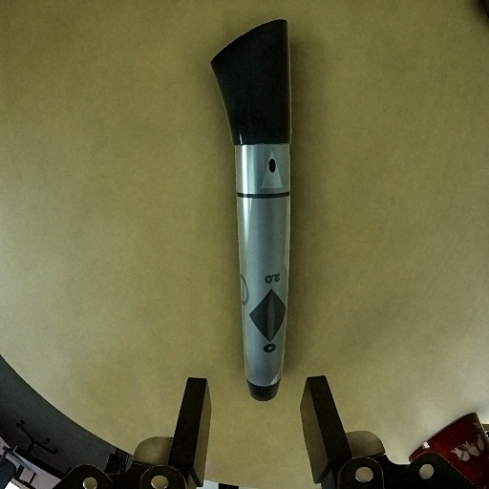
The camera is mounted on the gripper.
[request] I want to know how far point x=136, y=281 is from the camera. Answer in cm. No need to be exact. Format: JSON
[reply] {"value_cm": 9}
[request] Is point x=446, y=98 less than 30 cm from the gripper's fingertips? Format: JSON
[reply] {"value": true}
[request] How far should the end effector advance along its axis to be level with point x=423, y=430? Answer in cm. No need to be exact. Format: JSON
[reply] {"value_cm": 2}
